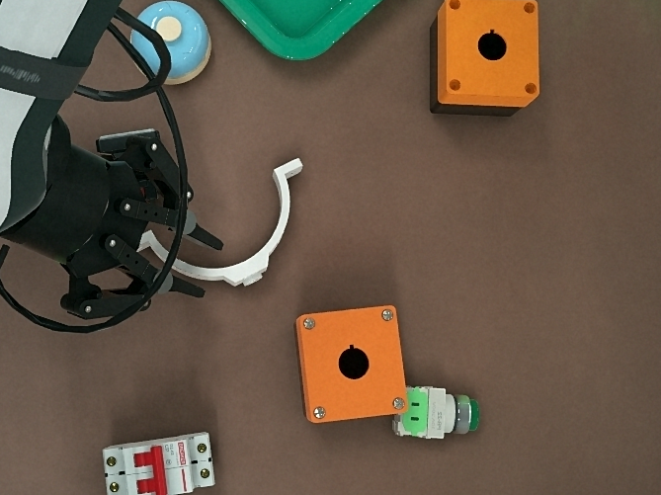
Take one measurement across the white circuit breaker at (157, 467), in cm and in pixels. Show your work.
Actual size: about 7.8 cm
Endpoints: (104, 475), (212, 459)
Apparent size = sqrt((212 - 104)^2 + (475 - 459)^2) = 109 px
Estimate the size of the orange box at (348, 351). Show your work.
Actual size: about 7.7 cm
Endpoints: (344, 310), (356, 417)
Apparent size = sqrt((356 - 344)^2 + (417 - 310)^2) = 108 px
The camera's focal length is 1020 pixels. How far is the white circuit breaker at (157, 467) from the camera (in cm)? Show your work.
Depth = focal length * actual size / apparent size = 1020 * 7.8 / 109 = 73.0 cm
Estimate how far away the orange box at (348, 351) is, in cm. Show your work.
Depth = focal length * actual size / apparent size = 1020 * 7.7 / 108 = 72.7 cm
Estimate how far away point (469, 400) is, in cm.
78.5
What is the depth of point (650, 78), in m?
0.86
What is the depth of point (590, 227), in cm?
83.7
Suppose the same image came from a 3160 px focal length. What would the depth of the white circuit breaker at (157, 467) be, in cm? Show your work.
Depth = focal length * actual size / apparent size = 3160 * 7.8 / 109 = 226.1 cm
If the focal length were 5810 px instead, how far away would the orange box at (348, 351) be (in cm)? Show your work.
Depth = focal length * actual size / apparent size = 5810 * 7.7 / 108 = 414.2 cm
